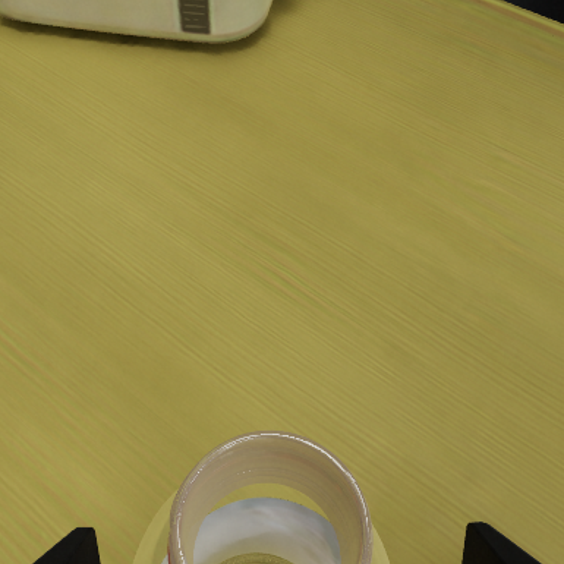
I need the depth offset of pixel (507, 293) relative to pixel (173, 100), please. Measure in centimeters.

-8.8 centimeters

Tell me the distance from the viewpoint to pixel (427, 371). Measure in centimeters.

34.0 centimeters

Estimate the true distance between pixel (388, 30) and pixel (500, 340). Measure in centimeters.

27.1 centimeters

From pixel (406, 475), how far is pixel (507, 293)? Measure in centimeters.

12.5 centimeters

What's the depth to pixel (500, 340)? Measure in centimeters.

35.1 centimeters

